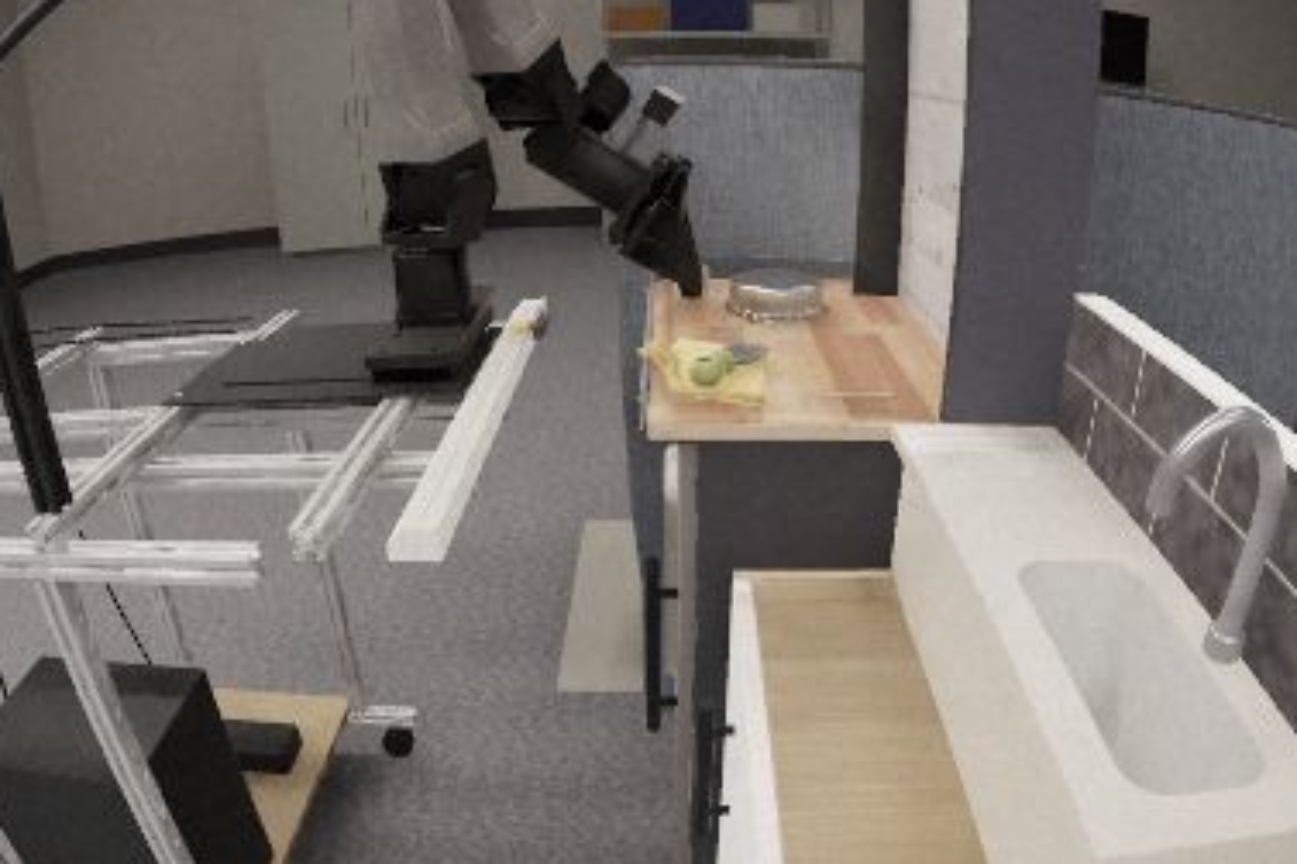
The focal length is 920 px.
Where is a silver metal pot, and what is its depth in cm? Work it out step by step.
Pixel: (792, 301)
Edge pixels: (730, 296), (821, 296)
Apparent span = 821 - 730 = 91 px
Physical span ≈ 8.3 cm
Distance = focal length · physical span / apparent span = 920 · 8.3 / 91 = 83.9 cm
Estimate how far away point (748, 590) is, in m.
0.633
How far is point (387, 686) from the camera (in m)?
1.301
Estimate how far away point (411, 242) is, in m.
0.693
